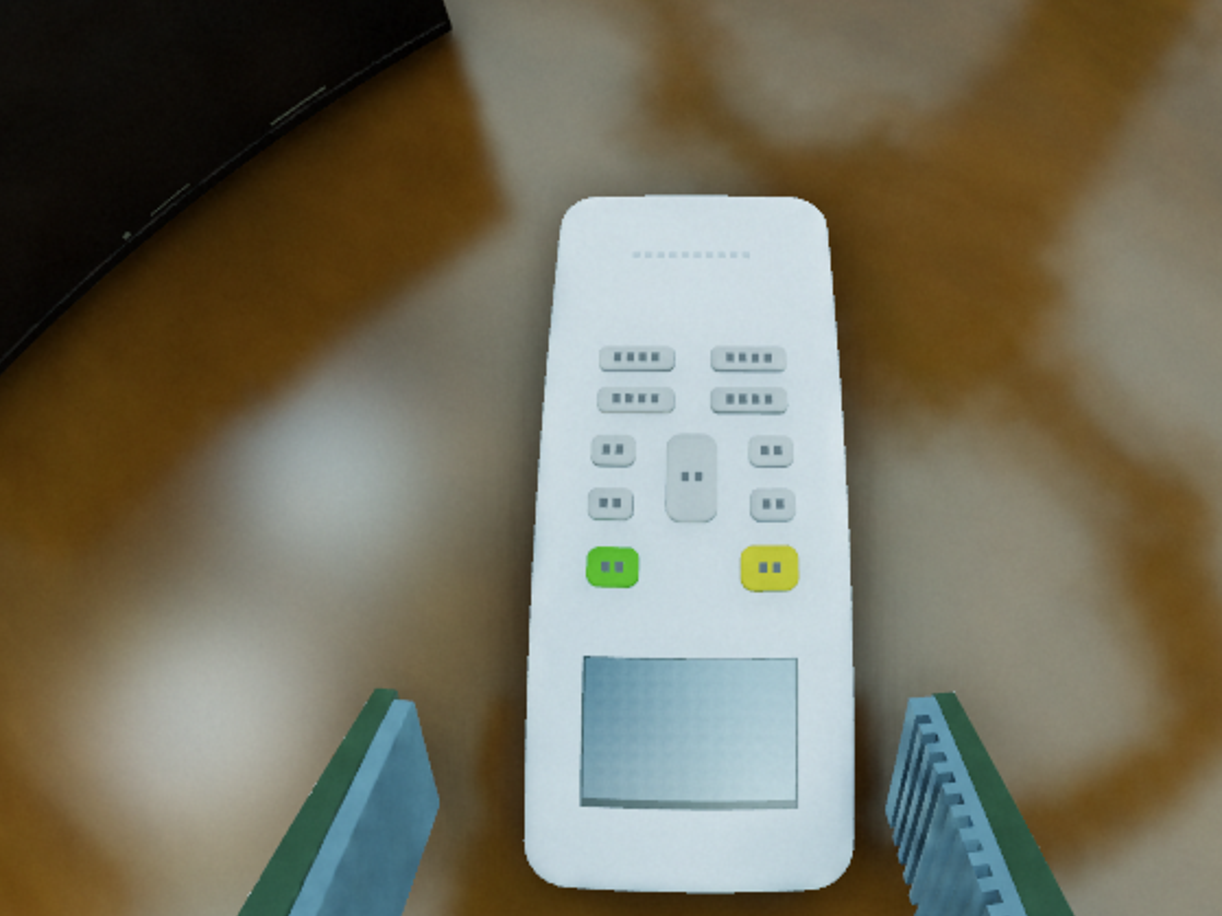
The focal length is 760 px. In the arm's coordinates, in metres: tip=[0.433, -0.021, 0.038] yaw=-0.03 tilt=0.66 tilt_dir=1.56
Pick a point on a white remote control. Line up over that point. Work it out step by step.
White remote control: pixel (652, 510)
Spot straight below the gripper: (665, 760)
Offset right in the image ≈ -0.002 m
Offset up in the image ≈ 0.042 m
Image right, in the arm's axes = (cos(yaw), sin(yaw)) = (cos(-0.03), sin(-0.03)) = (1.000, -0.030)
Image up, in the arm's axes = (-sin(yaw), cos(yaw)) = (0.030, 1.000)
Move = offset right × image right + offset up × image up = -0.002 × (1.000, -0.030) + 0.042 × (0.030, 1.000) = (-0.001, 0.042) m
New position = tip + move = (0.433, -0.021) + (-0.001, 0.042) = (0.432, 0.021) m
Distance to move = √((-0.001)² + 0.042²) = 0.042 m
Lined up before the move (within 0.02 m)? 0.042 ≥ 0.02, so no
